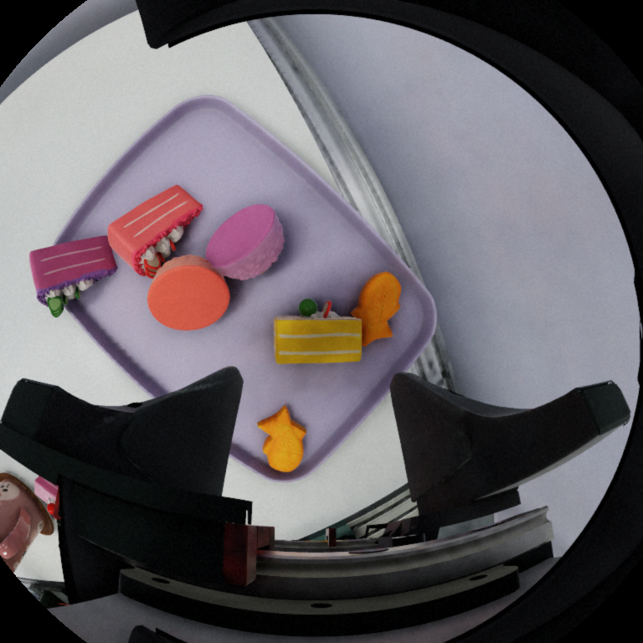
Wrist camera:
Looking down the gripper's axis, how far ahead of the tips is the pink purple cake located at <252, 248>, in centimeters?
around 5.8 cm

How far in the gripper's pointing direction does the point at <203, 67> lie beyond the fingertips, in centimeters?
around 22.0 cm

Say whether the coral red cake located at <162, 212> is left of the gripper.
yep

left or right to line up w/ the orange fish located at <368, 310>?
right

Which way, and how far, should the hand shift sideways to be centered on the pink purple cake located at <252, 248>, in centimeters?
3.8 cm left

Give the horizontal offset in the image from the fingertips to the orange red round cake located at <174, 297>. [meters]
0.093 m left

